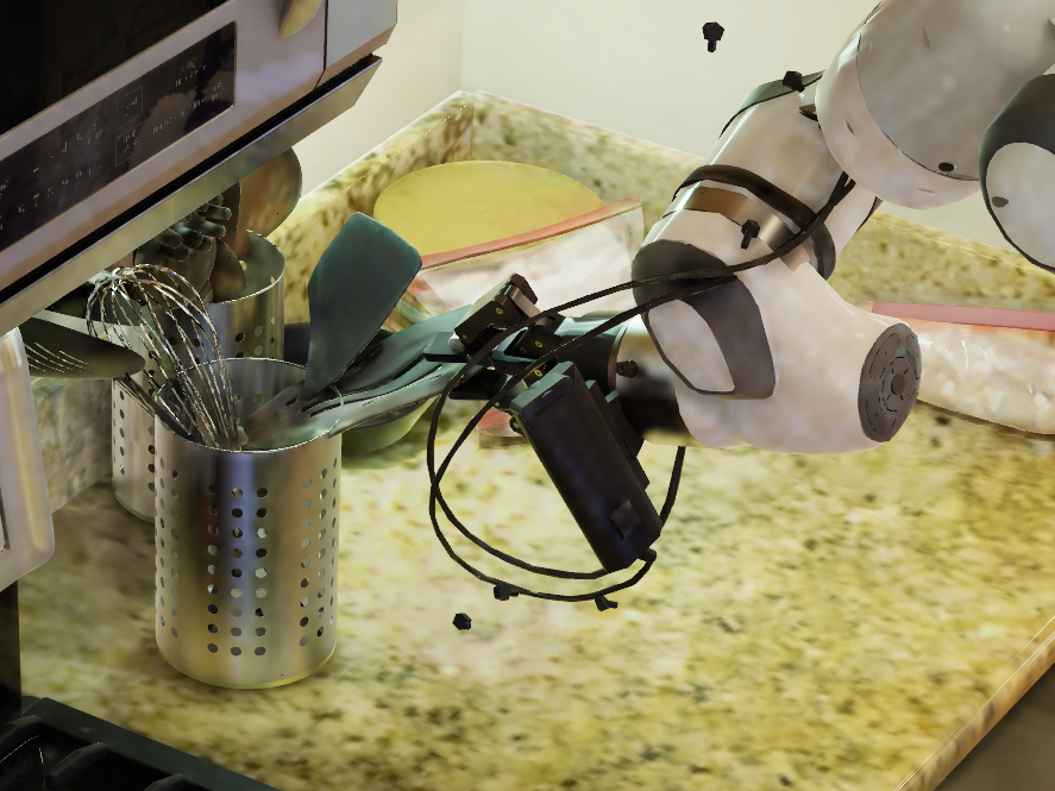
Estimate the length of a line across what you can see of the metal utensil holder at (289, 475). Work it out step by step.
Real size ~ 11.9 cm
Edge pixels: (155, 549), (338, 549)
Size in the image = 338 - 155 = 183 px
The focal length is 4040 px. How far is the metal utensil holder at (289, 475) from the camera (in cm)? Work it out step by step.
Distance from the camera = focal length * real size / size in the image = 4040 * 11.9 / 183 = 262.7 cm
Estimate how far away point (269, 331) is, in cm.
275.2
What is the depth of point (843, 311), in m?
2.294
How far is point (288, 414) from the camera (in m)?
2.621
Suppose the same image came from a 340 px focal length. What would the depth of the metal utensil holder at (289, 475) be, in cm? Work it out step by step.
Distance from the camera = focal length * real size / size in the image = 340 * 11.9 / 183 = 22.1 cm
